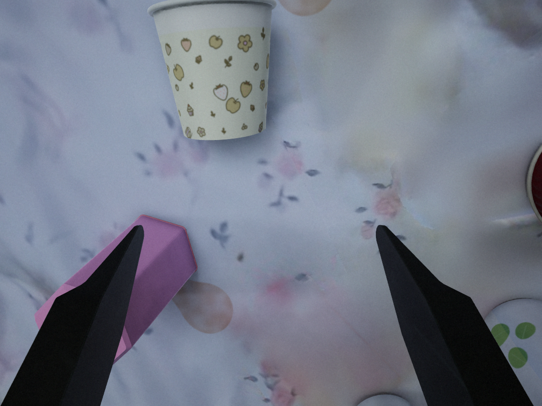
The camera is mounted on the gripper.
Prompt: sideways move needed to align with the cream printed paper cup at 209,47?
Response: left 24 millimeters

Prompt: What's the lateral misalignment of the spot at pixel 189,115 relative to the jaws?
Response: left 38 millimeters

Prompt: How far should you strafe to line up with the spot at pixel 197,5?
Response: left 28 millimeters

Prompt: Measured only along the gripper's pointing direction, how far away from the fingertips is the cream printed paper cup at 209,47?
Response: 78 millimeters

